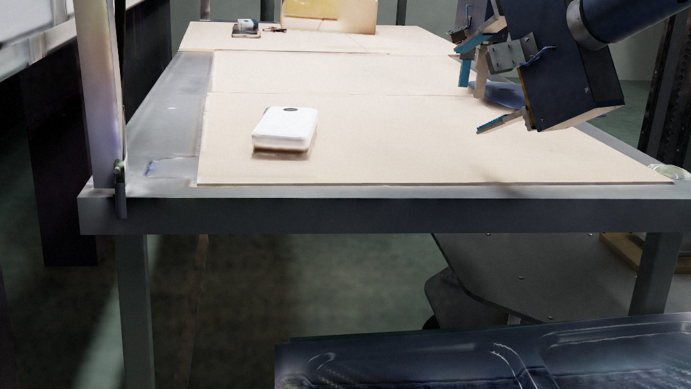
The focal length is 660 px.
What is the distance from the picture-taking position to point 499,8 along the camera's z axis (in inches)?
27.01

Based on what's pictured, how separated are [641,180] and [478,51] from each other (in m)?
0.399

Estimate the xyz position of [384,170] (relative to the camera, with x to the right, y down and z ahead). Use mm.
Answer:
(45, -28, 763)

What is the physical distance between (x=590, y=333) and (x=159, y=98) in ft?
2.359

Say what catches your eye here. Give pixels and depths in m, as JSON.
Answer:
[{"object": "cardboard sheet", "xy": [305, 41], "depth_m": 1.710}, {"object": "white power bank", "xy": [299, 126], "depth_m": 0.825}, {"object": "brown cardboard box", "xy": [332, 16], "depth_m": 1.904}]

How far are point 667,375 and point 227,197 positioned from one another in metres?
0.505

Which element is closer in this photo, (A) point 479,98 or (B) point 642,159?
(B) point 642,159

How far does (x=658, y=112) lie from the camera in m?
1.299

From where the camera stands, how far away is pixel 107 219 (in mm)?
657

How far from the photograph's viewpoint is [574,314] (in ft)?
3.645

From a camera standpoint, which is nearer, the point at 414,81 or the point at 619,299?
the point at 619,299

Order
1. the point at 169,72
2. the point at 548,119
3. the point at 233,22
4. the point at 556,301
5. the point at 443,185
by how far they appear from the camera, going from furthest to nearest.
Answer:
the point at 233,22 → the point at 169,72 → the point at 556,301 → the point at 443,185 → the point at 548,119

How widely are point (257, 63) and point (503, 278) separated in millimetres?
662

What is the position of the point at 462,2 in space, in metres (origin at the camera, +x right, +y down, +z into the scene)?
(0.205, -0.336, 1.160)

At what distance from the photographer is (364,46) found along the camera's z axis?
167.7cm

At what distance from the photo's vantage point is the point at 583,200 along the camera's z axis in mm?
718

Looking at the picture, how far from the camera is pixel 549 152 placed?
87.0 cm

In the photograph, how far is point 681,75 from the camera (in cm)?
121.5
